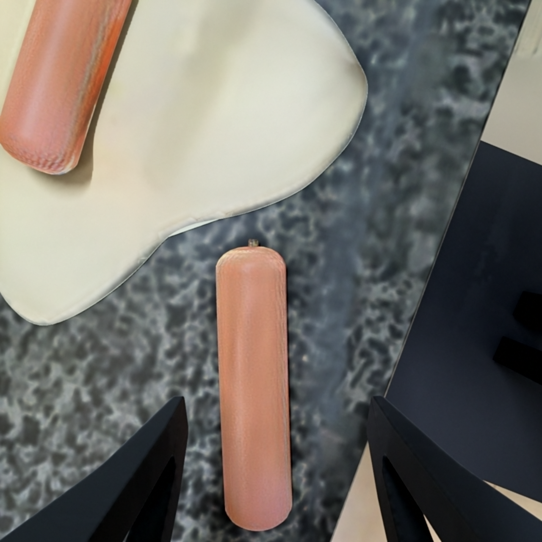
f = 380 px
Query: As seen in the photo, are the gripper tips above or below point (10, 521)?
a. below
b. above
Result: b
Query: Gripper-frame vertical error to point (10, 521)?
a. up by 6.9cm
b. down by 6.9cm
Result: b
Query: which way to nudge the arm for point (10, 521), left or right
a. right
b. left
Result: b
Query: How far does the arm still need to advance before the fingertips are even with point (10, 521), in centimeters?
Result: 1.1cm.
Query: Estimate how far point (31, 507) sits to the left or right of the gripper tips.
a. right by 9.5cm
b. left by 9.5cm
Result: b
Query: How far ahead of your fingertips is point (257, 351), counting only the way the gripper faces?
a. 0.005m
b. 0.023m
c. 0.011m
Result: b
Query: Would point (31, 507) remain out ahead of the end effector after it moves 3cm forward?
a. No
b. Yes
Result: a
